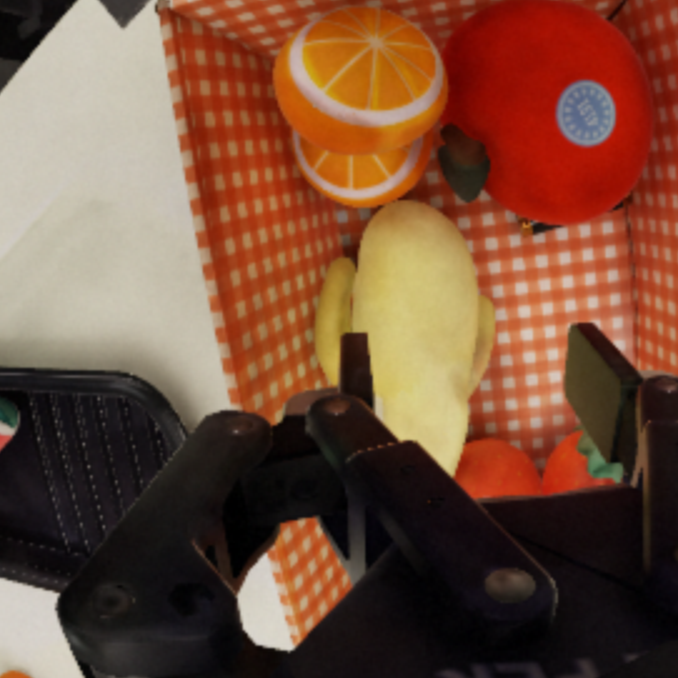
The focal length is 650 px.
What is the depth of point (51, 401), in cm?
34.5
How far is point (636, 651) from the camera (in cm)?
6.1
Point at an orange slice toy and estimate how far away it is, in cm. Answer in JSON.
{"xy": [371, 86], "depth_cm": 19.5}
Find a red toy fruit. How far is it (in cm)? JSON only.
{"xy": [539, 113], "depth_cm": 18.9}
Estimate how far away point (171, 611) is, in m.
0.069
